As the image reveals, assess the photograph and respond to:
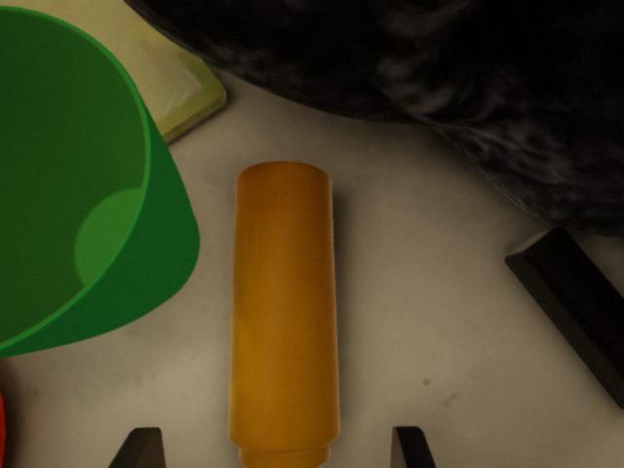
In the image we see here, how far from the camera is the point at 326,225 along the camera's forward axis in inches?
4.90

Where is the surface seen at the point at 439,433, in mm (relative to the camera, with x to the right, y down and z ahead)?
(46, 73, 135)

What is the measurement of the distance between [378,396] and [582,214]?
9.3 cm

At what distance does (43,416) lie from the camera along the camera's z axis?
0.136 meters

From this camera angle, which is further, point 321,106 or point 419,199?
point 419,199

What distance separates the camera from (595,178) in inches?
3.79

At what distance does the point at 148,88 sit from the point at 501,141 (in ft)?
0.461

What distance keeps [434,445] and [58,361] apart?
0.143 meters

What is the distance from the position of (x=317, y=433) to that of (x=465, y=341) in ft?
0.230

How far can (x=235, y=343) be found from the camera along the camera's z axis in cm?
11.5

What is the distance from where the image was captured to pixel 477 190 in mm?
156

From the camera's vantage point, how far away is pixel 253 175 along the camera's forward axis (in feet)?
0.403

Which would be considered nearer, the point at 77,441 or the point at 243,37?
the point at 243,37

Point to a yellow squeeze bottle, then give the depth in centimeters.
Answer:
(301, 299), 11.2 centimeters

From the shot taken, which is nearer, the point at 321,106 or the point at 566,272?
the point at 321,106

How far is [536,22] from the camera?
0.212 feet

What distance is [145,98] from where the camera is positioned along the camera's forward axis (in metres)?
0.158

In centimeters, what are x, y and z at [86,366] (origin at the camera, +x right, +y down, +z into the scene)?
(-8.5, 5.0, 14.0)
